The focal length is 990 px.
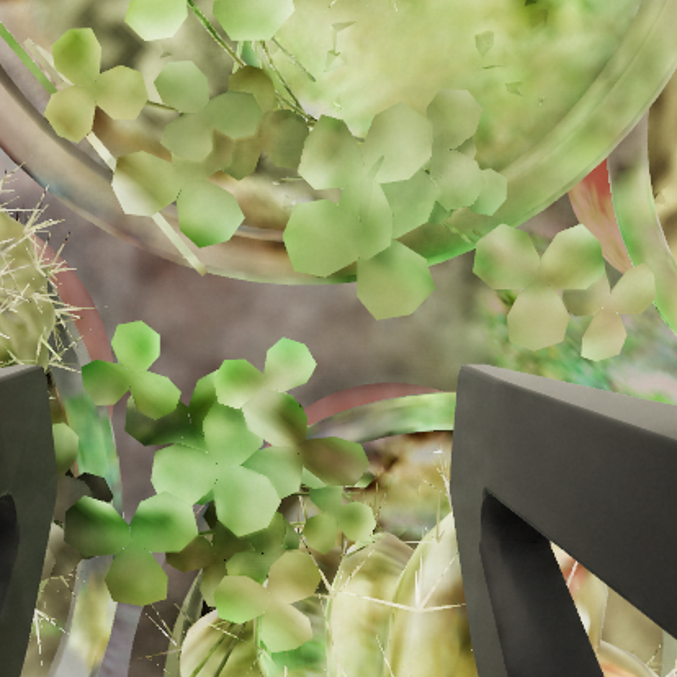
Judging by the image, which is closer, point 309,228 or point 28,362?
point 309,228

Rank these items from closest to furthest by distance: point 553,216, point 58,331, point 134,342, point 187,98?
point 187,98 < point 134,342 < point 58,331 < point 553,216

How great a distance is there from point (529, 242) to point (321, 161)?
31 millimetres

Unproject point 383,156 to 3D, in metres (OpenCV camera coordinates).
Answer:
(0.004, -0.017, 0.092)

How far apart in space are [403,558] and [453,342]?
0.328ft

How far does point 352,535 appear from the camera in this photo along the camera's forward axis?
11.2 centimetres

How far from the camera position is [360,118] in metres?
0.138

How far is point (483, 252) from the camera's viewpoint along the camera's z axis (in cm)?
11.6

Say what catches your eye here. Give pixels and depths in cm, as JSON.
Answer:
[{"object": "clover weed", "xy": [234, 430], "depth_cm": 10.6}]

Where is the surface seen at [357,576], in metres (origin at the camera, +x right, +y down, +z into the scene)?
(0.002, 0.029, 0.121)

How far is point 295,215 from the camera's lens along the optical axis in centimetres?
9.4

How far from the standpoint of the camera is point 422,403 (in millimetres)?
147

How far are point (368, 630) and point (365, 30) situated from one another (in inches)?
3.09

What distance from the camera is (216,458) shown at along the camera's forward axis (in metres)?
0.106

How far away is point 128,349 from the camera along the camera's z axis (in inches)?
4.01

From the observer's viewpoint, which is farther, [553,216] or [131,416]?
[553,216]

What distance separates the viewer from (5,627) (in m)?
0.081

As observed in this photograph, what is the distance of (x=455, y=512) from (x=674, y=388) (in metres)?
0.154
